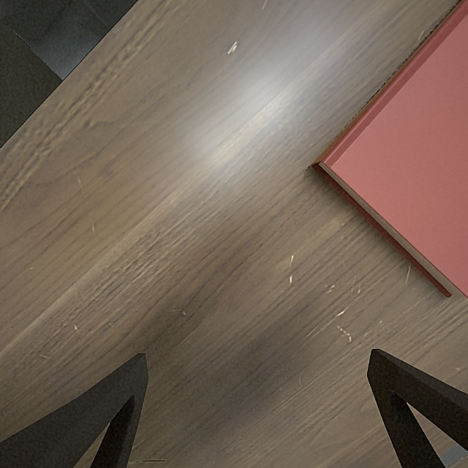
left-right and up-down from the tool axis to the spot at pixel (x=266, y=115) ... Right: 1.5 cm, then up: 10.5 cm
tool tip to the spot at pixel (x=254, y=61) along axis ... 13.3 cm
tool tip to the spot at pixel (x=267, y=254) ... 11.8 cm
